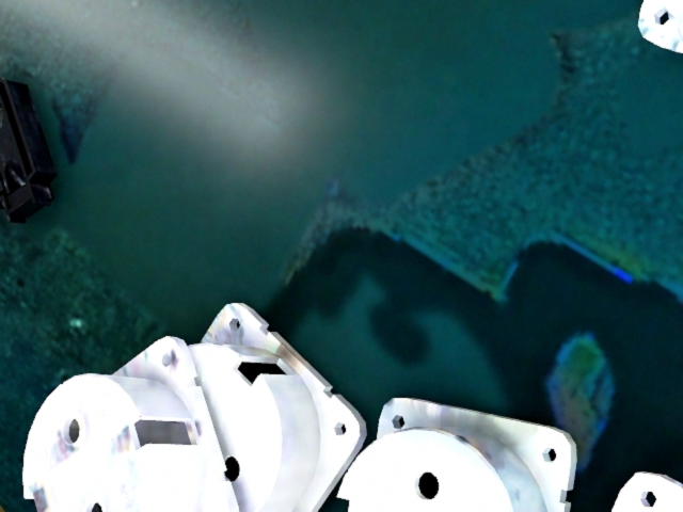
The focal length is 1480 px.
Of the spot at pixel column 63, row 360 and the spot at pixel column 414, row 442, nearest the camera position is the spot at pixel column 414, row 442.
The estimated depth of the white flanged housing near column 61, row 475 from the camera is 31.4 centimetres.
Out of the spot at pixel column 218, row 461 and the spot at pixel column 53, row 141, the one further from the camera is the spot at pixel column 53, row 141.
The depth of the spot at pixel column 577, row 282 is 29.3 centimetres.
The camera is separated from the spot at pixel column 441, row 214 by 31.1 centimetres.
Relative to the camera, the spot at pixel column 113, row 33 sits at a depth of 36.5 centimetres.
